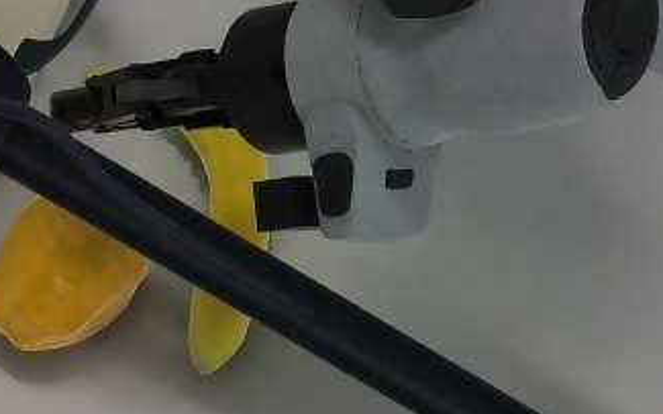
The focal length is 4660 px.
- Which has the lower depth value, the spot at pixel 615,5 or the spot at pixel 645,100?
= spot at pixel 615,5
- Report the point-to-point distance between the spot at pixel 33,341 and the spot at pixel 615,5. Give it in cm. Just the number.
= 43
- Is the spot at pixel 582,392 less than 330 cm from the camera?
= yes
- Give the depth of the spot at pixel 351,56 relative to the camera. Give it in cm. Just the number.
= 225
- Report the depth value at the spot at pixel 343,402. Give it in cm. Just the number.
= 250
- The spot at pixel 343,402 is how far from the spot at pixel 519,92? Give it in cm. Just the number.
= 34
